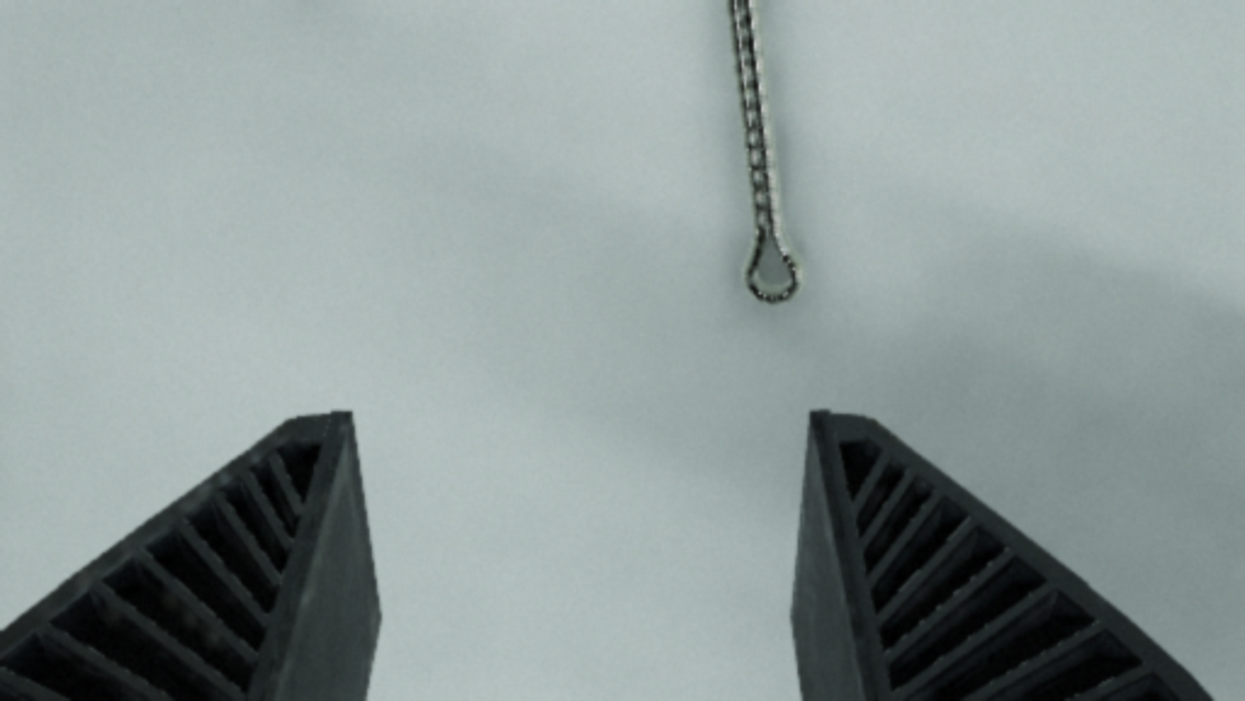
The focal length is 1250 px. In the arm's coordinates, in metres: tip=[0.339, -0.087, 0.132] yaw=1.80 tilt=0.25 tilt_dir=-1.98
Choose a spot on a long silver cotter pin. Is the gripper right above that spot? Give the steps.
Long silver cotter pin: pixel (769, 205)
Going straight down, the gripper lands at: (736, 214)
Error right in the picture ≈ 0.005 m
Error up in the picture ≈ 0.004 m
Picture right, in the arm's axes = (cos(yaw), sin(yaw)) = (cos(1.80), sin(1.80)) = (-0.227, 0.974)
Picture up, in the arm's axes = (-sin(yaw), cos(yaw)) = (-0.974, -0.227)
Move = error right × picture right + error up × picture up = 0.005 × (-0.227, 0.974) + 0.004 × (-0.974, -0.227) = (-0.005, 0.004) m
New position = tip + move = (0.339, -0.087) + (-0.005, 0.004) = (0.334, -0.083) m
Distance to move = √((-0.005)² + 0.004²) = 0.006 m
Lined up (within 0.02 m)? 0.006 < 0.02, so yes
